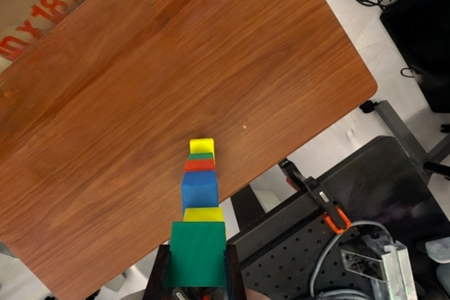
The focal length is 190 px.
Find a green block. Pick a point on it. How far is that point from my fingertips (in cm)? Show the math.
Where the fingertips would meet: pixel (198, 257), depth: about 10.6 cm
Green block: pixel (196, 252), depth: about 9.7 cm
Ahead = object depth - fingertip depth = 9.7 - 10.6 = -0.9 cm
Right of the fingertips: about -0.1 cm
Down from the fingertips: about -0.9 cm
Straight-line distance = sqrt(ahead^2 + right^2 + down^2) = sqrt((-0.9)^2 + (-0.1)^2 + (-0.9)^2) = 1.3 cm
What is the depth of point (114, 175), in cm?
28.5
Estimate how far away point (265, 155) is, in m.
0.28
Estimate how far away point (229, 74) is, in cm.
26.8
